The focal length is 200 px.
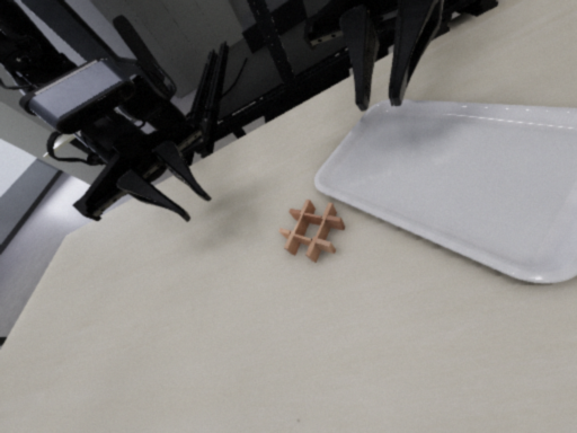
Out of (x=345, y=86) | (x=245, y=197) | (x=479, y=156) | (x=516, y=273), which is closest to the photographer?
(x=516, y=273)

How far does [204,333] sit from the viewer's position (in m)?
0.271

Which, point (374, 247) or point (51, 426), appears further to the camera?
point (51, 426)

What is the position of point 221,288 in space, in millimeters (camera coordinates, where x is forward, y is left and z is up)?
(296, 98, -104)

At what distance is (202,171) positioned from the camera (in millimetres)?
492

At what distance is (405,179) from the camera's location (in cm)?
25.2

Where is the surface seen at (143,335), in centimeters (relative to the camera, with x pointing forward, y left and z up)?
(31.5, 22.4, -18.4)

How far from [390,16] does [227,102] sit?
22.80 inches

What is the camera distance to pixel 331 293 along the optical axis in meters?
0.227

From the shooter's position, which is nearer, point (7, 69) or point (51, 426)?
point (7, 69)

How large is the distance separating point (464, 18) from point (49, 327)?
102.5 cm

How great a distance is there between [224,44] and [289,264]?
1153 mm

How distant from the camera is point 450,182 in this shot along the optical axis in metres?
0.228

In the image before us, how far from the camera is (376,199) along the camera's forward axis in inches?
10.12

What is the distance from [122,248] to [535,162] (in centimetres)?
70.2

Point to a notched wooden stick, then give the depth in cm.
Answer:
[314, 253], 24.3 cm

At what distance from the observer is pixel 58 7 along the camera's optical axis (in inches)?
12.34

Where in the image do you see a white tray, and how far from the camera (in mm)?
(526, 191), 195 mm

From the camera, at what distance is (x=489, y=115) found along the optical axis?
24.4cm
